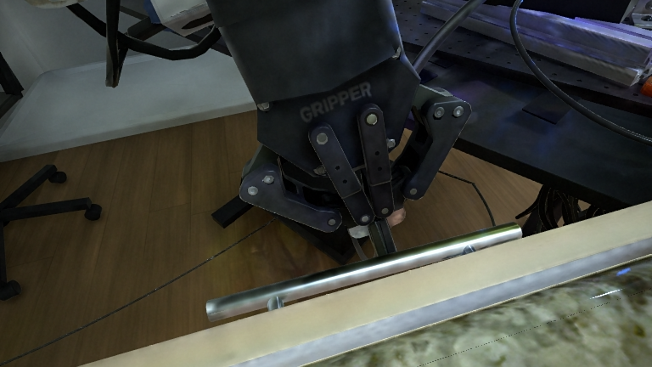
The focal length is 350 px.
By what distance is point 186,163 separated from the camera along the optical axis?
1.48m

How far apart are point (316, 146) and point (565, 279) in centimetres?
13.9

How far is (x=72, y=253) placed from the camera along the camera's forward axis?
1.18 meters

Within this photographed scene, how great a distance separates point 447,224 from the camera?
1.15 meters

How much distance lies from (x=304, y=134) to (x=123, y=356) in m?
0.12

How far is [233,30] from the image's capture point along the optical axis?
0.433 feet

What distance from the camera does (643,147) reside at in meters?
0.31

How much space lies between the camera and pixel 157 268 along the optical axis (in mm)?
1110

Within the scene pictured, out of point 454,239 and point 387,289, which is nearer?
point 387,289

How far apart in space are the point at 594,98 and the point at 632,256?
0.26 m

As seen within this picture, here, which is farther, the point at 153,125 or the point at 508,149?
the point at 153,125

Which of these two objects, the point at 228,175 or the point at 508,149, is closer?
the point at 508,149

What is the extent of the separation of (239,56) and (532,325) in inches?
5.47

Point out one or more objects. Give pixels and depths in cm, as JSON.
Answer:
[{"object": "office chair", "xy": [84, 203], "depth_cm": 122.6}, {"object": "cord", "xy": [539, 73], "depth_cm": 32.6}]

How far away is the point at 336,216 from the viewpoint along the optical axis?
0.629ft

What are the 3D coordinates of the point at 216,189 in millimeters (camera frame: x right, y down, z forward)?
(-424, 25, 1350)

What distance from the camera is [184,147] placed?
1.56 metres

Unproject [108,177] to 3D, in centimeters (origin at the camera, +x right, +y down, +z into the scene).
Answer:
(-90.8, -2.3, 144.8)
